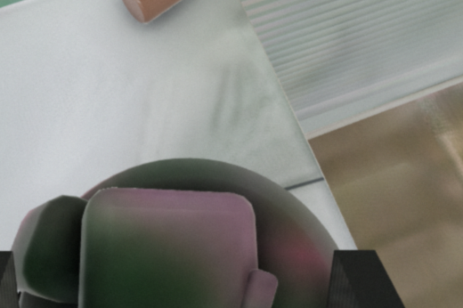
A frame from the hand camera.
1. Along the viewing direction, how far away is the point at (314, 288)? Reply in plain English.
The point at (314, 288) sits about 14.1 cm away.
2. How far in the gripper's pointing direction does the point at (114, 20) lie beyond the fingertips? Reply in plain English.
28.7 cm.
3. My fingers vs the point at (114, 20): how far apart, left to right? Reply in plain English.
3.1 cm to the left or so.
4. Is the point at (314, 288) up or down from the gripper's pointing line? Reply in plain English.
In the gripper frame, the vertical direction toward the point at (314, 288) is down.
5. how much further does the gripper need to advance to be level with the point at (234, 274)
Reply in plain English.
Looks like 0.6 cm.
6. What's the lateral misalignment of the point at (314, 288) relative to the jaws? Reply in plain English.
Roughly 3.3 cm to the right for the point at (314, 288).
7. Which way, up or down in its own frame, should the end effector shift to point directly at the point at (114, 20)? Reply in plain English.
In the gripper frame, pointing straight at the point at (114, 20) requires the gripper to move down.
